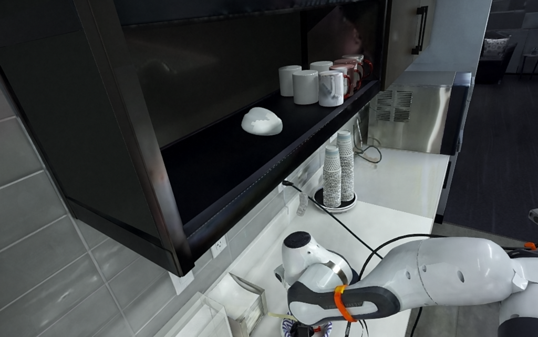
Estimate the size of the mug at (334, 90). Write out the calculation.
Real size: about 11.3 cm
Edges: (334, 70), (335, 106)
Size in the image = sqrt((335 - 334)^2 + (106 - 70)^2) = 36 px
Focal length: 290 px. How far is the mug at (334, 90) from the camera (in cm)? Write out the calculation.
Depth = focal length * real size / size in the image = 290 * 11.3 / 36 = 91.0 cm
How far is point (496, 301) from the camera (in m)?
0.449
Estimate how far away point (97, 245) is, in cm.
66.1
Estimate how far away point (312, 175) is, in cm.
162.1
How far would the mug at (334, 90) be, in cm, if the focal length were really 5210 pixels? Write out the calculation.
Depth = focal length * real size / size in the image = 5210 * 11.3 / 36 = 1635.4 cm
